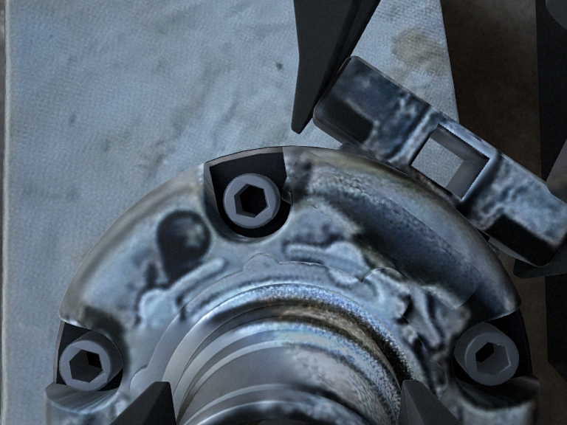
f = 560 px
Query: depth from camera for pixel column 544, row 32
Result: about 600 millimetres
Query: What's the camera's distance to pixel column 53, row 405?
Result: about 130 millimetres
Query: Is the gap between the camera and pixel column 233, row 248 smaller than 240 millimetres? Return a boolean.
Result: true
